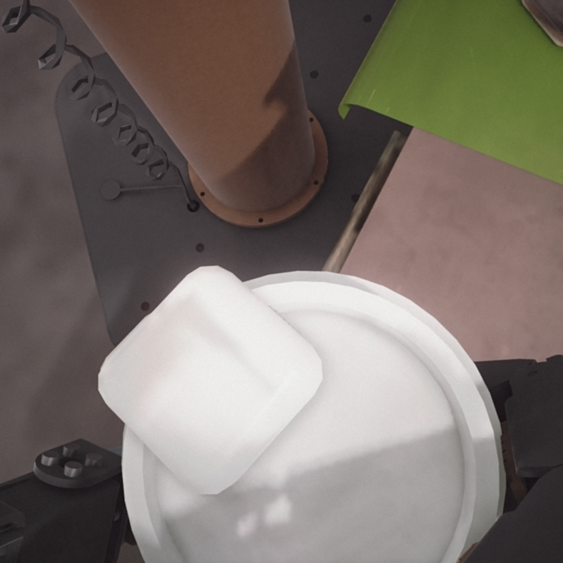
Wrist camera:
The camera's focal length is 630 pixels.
The spot at pixel 167,141 lies at roughly eighty-eight centimetres from the camera.
From the lens, the spot at pixel 108,228 is about eighty-seven centimetres away.
Between the spot at pixel 128,429 and the spot at pixel 127,95, the nearer to the camera turns out to be the spot at pixel 128,429.
Along the camera's viewing axis, the spot at pixel 338,392 is thirteen centimetres out.
The direct distance between the spot at pixel 167,141 and the spot at pixel 128,429 works out to eighty centimetres.
